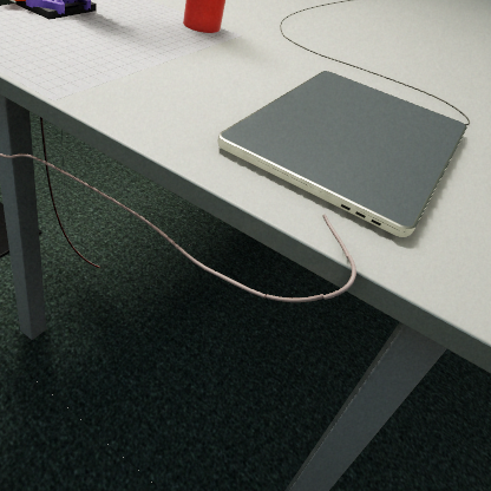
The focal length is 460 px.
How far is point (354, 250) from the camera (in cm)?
39.4
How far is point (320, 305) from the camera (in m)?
1.337
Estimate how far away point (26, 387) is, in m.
1.007
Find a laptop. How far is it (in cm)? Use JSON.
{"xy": [379, 177], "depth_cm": 46.5}
